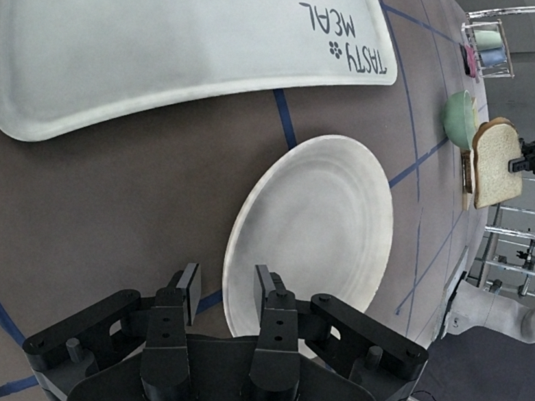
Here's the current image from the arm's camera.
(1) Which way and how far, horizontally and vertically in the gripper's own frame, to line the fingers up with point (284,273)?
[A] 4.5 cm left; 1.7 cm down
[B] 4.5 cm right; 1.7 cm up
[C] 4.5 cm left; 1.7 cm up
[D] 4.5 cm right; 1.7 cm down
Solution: [D]
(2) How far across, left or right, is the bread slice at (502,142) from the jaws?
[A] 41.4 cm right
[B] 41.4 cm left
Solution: [A]
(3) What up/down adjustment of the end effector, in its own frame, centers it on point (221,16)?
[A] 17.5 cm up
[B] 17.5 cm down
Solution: [A]
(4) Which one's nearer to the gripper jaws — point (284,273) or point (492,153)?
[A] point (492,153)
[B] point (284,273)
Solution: [B]
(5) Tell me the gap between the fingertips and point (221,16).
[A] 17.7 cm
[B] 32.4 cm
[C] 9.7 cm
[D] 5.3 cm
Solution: [A]
